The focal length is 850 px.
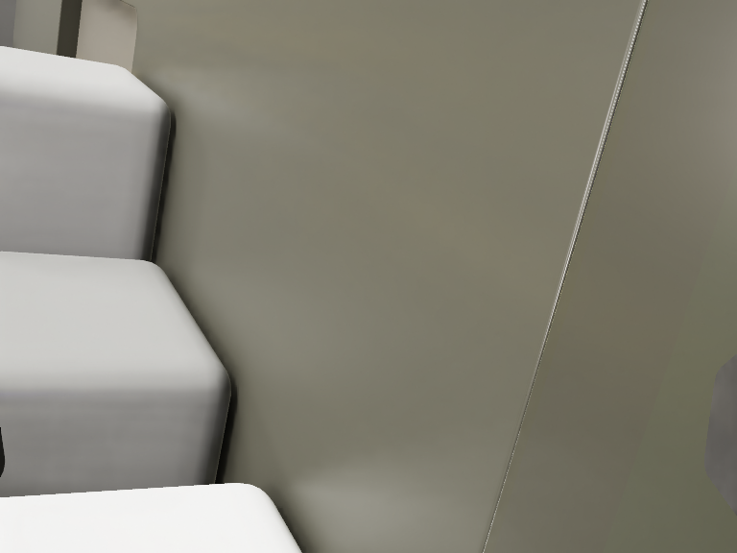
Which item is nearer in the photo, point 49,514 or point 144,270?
point 49,514

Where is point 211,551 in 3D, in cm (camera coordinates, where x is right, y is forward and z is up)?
(-8.3, 45.1, -14.5)

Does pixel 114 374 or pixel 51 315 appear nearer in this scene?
pixel 114 374

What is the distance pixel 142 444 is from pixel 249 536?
5.67 inches

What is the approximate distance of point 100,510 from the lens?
0.464 meters

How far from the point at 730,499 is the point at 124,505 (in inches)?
17.23

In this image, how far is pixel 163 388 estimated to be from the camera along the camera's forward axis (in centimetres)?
57.6

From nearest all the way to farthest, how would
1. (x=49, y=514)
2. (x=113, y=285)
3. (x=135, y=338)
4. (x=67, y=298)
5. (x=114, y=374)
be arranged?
(x=49, y=514), (x=114, y=374), (x=135, y=338), (x=67, y=298), (x=113, y=285)

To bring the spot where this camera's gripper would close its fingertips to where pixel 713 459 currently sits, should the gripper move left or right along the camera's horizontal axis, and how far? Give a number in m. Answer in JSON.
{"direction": "right", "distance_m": 0.037}

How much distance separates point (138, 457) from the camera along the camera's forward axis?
0.583 metres

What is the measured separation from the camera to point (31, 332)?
23.01 inches

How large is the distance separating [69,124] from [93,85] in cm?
4.3

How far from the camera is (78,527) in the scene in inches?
17.58

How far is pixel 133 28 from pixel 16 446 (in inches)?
30.40

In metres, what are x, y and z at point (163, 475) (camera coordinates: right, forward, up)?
(-0.143, 0.597, -0.139)

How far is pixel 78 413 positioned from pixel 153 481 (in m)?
0.078

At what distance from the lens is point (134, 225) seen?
0.813 m

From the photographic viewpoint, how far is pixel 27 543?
42.6 cm

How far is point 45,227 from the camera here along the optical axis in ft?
2.553

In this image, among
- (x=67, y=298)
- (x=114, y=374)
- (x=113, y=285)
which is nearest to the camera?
(x=114, y=374)

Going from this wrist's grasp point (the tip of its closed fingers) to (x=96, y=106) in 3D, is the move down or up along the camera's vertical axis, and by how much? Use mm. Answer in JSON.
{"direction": "up", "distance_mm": 166}

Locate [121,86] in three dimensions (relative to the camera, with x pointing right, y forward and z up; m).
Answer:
(-0.230, 0.794, 0.176)

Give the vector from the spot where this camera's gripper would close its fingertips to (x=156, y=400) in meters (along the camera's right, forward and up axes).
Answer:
(-0.141, 0.485, -0.069)

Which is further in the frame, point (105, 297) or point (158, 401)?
point (105, 297)

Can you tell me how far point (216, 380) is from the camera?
0.596 meters

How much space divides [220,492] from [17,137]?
0.405 metres

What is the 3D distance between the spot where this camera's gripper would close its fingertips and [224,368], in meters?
0.537
